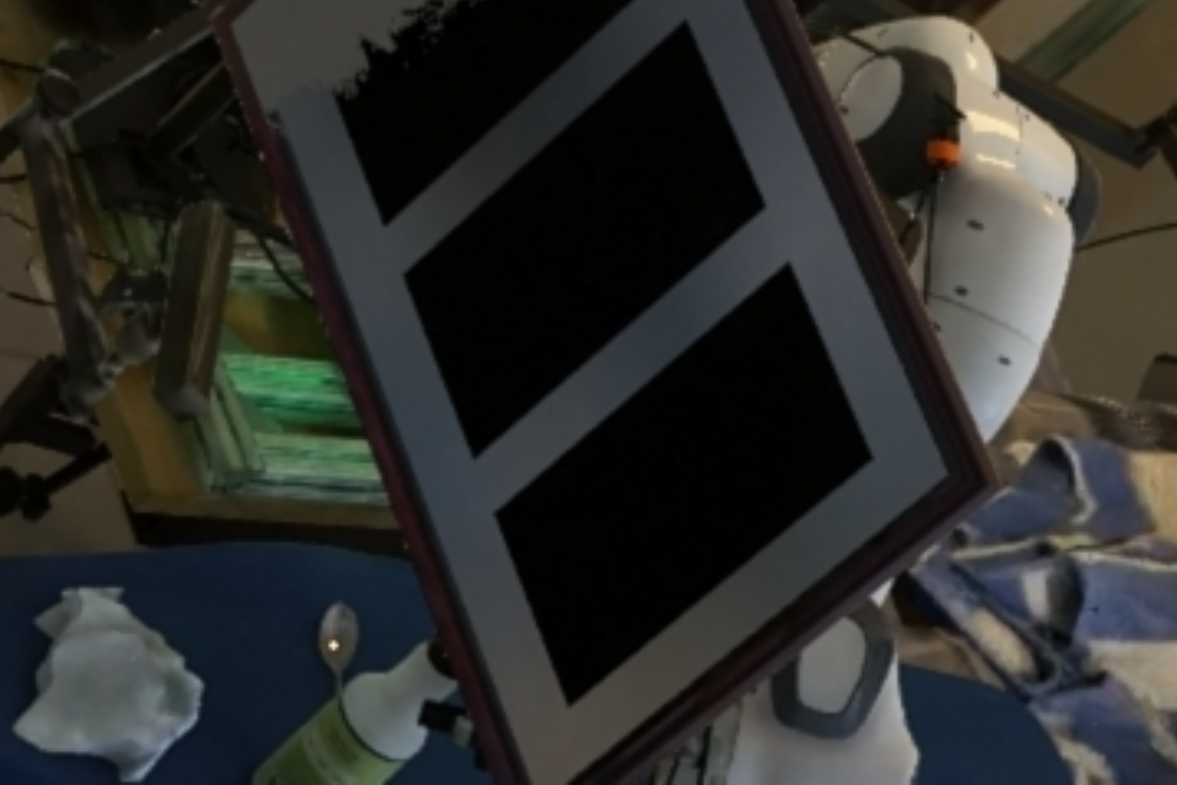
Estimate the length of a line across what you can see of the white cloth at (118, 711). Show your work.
Real size: about 10.8 cm
Endpoints: (52, 645), (161, 753)
Size in the image = sqrt((161 - 52)^2 + (753 - 645)^2) = 153 px
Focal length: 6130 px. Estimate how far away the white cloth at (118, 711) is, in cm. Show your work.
Distance from the camera = focal length * real size / size in the image = 6130 * 10.8 / 153 = 432.7 cm
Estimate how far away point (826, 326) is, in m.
3.62
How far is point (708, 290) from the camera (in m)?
3.70
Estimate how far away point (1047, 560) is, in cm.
548.1
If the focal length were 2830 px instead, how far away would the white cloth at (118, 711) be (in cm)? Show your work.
Distance from the camera = focal length * real size / size in the image = 2830 * 10.8 / 153 = 199.8 cm
